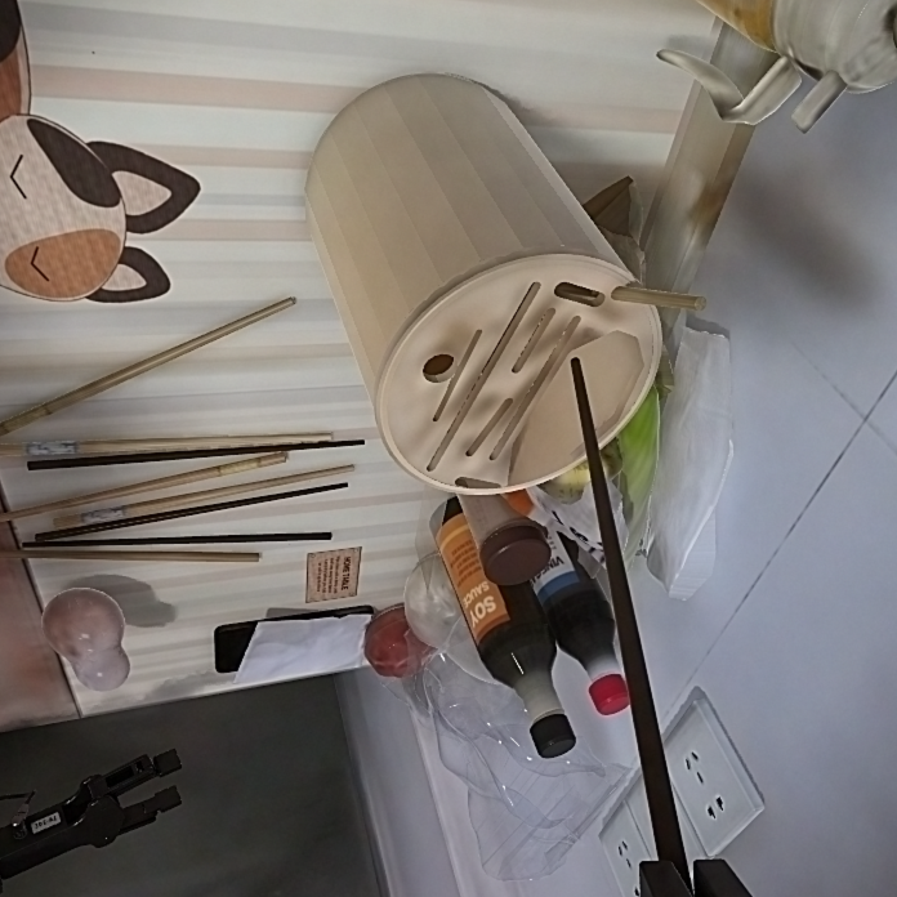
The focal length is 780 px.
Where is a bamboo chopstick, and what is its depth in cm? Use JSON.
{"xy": [175, 499], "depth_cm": 63.7}
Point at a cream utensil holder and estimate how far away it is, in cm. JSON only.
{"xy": [467, 275], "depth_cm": 34.1}
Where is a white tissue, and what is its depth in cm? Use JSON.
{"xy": [335, 642], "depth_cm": 84.1}
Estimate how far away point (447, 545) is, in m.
0.716
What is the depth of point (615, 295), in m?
0.366
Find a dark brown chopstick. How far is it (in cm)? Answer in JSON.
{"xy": [656, 773], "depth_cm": 20.0}
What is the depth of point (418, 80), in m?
0.453
